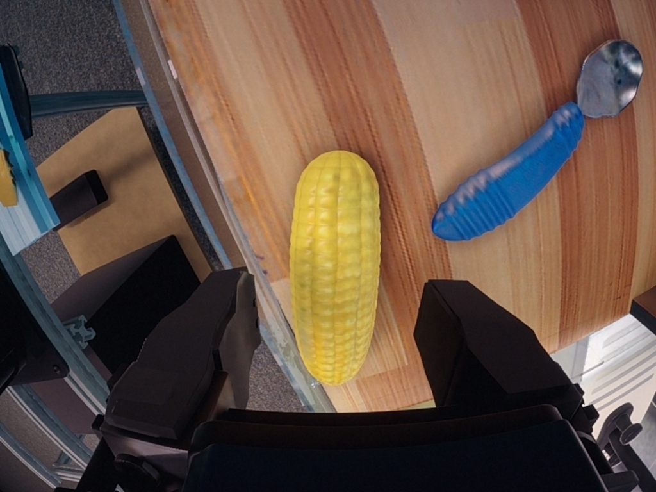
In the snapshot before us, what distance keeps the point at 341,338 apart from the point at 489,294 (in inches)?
3.07

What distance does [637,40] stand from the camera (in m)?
0.093

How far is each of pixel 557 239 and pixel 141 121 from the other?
0.530m

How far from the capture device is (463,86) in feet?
0.361

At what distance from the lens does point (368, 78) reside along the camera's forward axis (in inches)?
4.33

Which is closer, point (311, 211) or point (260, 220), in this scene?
point (311, 211)

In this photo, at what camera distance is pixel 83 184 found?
17.24 inches

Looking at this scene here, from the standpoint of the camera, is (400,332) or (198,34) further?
(400,332)

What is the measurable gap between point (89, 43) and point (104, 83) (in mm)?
109

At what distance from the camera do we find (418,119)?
116mm

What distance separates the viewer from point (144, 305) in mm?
383

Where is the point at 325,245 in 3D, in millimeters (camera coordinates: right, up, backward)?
(-1, 0, -103)

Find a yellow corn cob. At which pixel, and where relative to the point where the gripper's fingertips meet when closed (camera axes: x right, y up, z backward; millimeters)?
(331, 300), offset (-3, 2, -17)

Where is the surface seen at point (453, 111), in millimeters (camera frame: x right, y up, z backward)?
(47, 50, -114)

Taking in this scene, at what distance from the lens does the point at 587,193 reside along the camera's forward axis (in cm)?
12.6

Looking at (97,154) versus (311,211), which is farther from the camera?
(97,154)

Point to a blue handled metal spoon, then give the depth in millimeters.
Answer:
[488, 210], 115 millimeters

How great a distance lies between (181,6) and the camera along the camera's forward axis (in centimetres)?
9.7

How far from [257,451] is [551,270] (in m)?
0.168
